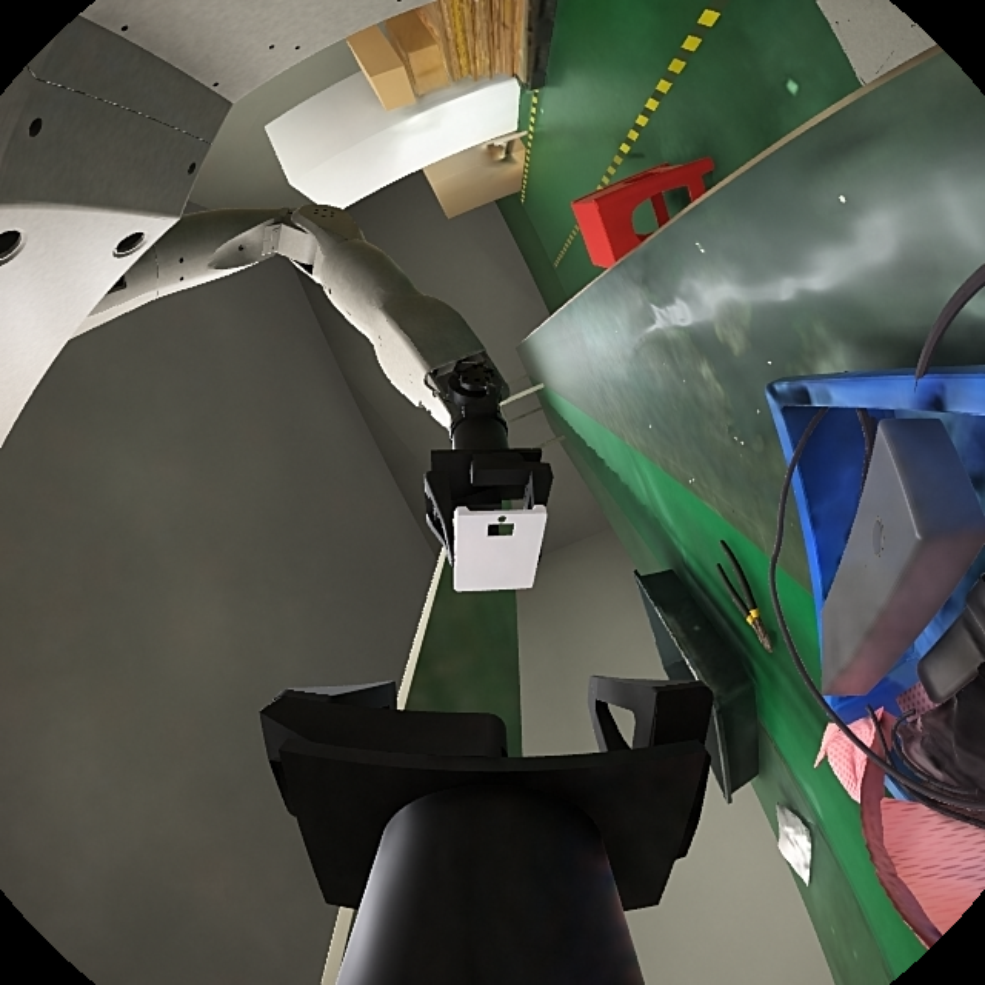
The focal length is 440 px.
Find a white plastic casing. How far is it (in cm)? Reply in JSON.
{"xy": [474, 545], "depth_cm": 33.1}
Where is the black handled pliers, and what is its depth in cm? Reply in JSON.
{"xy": [742, 607], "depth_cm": 49.3}
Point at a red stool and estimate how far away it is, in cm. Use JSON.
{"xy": [613, 202], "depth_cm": 112.2}
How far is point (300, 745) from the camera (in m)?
0.086
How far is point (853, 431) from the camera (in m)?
0.157
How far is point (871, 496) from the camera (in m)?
0.107
